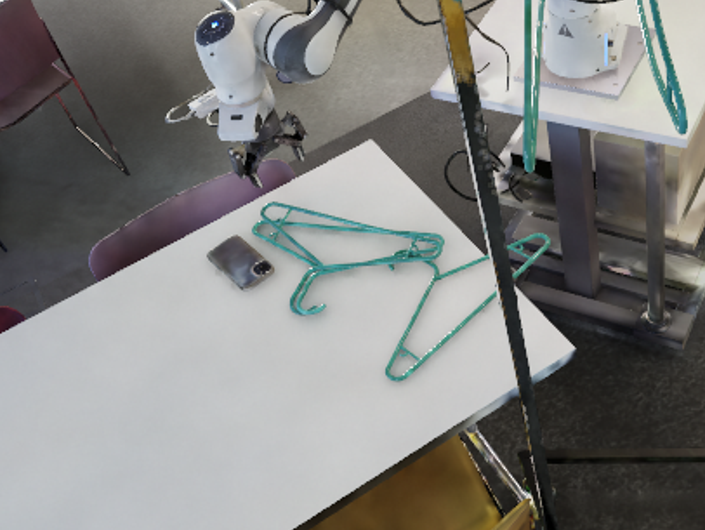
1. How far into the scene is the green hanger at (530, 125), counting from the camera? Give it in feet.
3.1 feet.
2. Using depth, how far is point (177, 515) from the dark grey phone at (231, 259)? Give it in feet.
1.8 feet.
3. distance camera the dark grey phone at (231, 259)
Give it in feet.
6.3 feet.
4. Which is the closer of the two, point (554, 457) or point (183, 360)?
Point (183, 360).
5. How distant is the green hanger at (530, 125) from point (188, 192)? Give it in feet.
4.2 feet.
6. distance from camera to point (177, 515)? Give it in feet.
5.1 feet.
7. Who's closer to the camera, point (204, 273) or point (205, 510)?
Point (205, 510).
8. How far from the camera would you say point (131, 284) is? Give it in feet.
6.4 feet.
